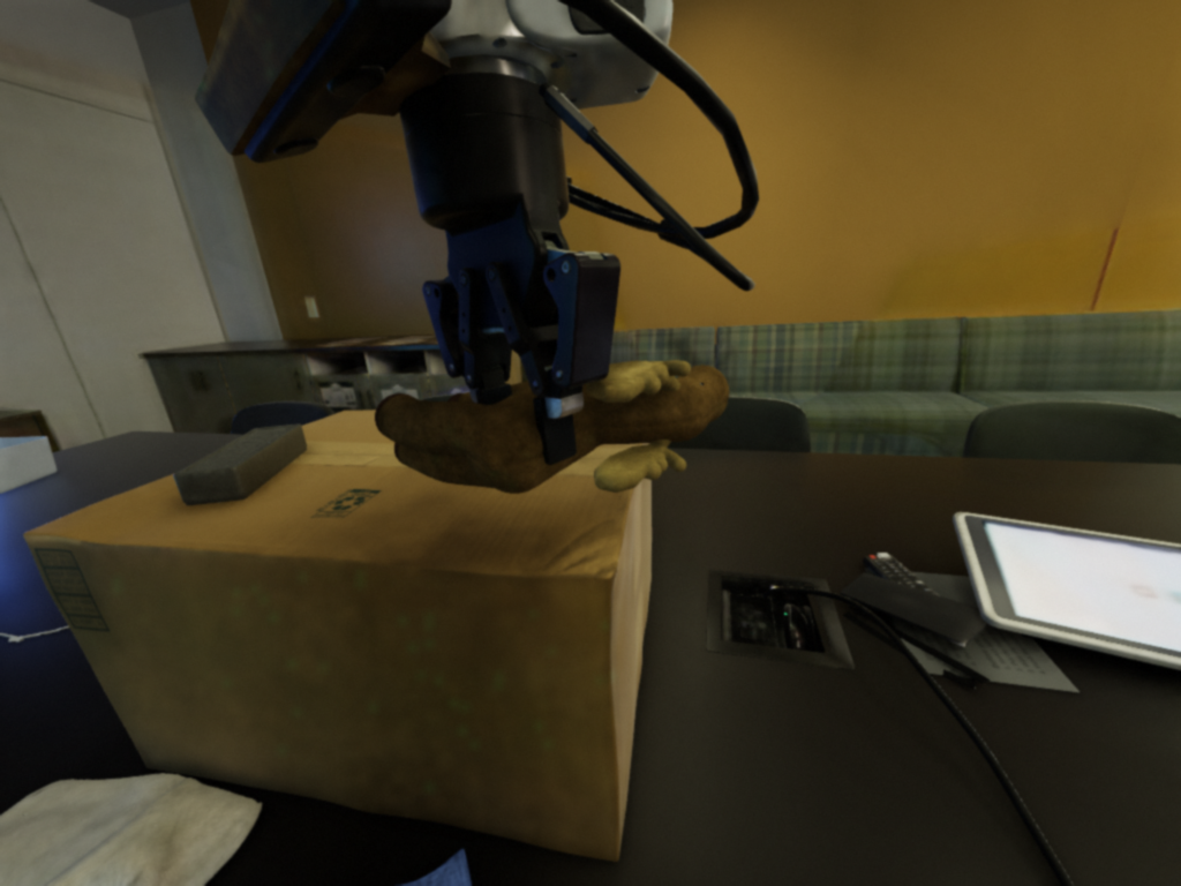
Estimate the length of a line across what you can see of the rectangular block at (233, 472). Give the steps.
True span ≈ 12.6 cm
Edge pixels: (183, 501), (303, 433)
Apparent span = √((303 − 183)² + (501 − 433)²) = 138 px
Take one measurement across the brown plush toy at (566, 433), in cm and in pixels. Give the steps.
True span ≈ 21.4 cm
Edge pixels: (396, 458), (722, 412)
Apparent span = √((722 − 396)² + (458 − 412)²) = 329 px
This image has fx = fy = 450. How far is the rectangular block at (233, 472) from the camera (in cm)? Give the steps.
Distance from the camera = focal length × true span / apparent span = 450 × 12.6 / 138 = 41.1 cm
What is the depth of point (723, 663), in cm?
51.4
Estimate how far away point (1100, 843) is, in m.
0.337
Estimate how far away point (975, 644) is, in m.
0.517
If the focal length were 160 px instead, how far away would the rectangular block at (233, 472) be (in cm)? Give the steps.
Distance from the camera = focal length × true span / apparent span = 160 × 12.6 / 138 = 14.6 cm
